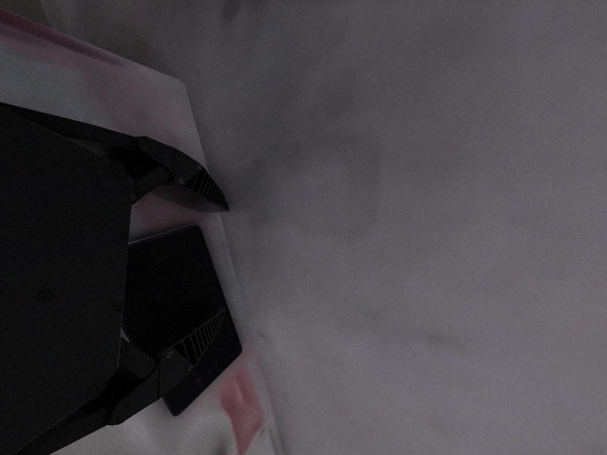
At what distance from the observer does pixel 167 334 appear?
4.37 inches

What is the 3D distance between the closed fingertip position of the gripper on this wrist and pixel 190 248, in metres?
0.029

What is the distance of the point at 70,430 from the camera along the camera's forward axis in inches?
2.38

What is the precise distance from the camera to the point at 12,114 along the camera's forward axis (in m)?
0.043

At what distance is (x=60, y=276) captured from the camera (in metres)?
0.049

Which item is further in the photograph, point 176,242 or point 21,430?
point 176,242

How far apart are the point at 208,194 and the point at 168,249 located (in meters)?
0.057

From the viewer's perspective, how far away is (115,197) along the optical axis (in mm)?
63

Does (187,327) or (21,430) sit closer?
(21,430)

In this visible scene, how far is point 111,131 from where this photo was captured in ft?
0.249

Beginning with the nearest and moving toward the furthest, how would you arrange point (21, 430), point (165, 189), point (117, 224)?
1. point (21, 430)
2. point (117, 224)
3. point (165, 189)

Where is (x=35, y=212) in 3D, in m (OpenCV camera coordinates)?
(-0.067, -0.004, 0.046)

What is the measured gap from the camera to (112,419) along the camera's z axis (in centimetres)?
7.1

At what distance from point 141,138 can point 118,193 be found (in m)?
0.039

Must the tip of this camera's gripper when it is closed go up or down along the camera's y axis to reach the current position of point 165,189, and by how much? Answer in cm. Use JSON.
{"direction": "up", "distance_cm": 5.2}

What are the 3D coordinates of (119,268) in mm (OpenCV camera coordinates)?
(-64, 14, 63)

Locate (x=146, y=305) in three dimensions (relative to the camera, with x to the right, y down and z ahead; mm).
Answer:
(-119, 59, 137)

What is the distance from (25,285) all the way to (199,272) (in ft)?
0.422

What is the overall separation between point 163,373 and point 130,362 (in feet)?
0.074

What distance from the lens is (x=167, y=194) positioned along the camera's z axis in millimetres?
120

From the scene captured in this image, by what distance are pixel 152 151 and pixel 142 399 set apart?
11.7cm

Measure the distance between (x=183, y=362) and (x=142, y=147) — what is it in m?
0.119

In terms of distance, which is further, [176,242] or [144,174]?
[176,242]

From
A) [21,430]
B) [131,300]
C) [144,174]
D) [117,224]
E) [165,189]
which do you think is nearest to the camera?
[21,430]

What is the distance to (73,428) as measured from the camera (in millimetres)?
61

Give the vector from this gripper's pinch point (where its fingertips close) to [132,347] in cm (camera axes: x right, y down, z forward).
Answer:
(0.3, 2.3, -9.7)
